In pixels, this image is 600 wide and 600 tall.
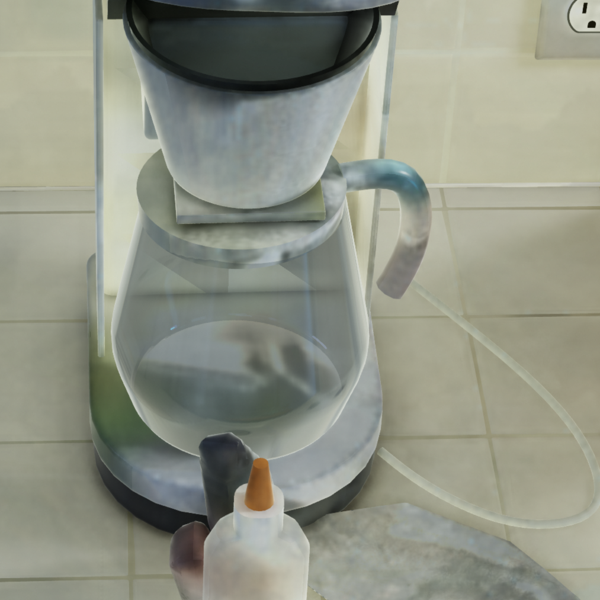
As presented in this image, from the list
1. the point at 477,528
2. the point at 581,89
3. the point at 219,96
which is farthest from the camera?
the point at 581,89

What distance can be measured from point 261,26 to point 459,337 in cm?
32.4

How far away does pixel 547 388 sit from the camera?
1.466 metres

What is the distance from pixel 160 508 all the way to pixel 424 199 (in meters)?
0.233

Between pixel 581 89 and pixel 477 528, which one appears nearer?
pixel 477 528

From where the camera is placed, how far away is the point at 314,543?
134.9 centimetres

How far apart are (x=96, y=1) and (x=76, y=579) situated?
12.86 inches

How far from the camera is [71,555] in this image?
4.402ft

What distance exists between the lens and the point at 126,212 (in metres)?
1.401

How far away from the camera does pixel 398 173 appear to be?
4.268ft

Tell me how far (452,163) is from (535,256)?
95 mm

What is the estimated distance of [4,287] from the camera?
4.975ft

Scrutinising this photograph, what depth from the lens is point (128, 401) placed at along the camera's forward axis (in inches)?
53.98

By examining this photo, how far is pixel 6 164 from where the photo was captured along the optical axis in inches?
62.35

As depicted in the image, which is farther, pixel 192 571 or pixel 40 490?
pixel 40 490

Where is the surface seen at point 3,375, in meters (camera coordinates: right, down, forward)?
(-0.184, 0.047, 1.453)

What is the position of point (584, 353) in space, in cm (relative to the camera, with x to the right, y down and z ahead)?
(18.1, 3.4, 149.2)
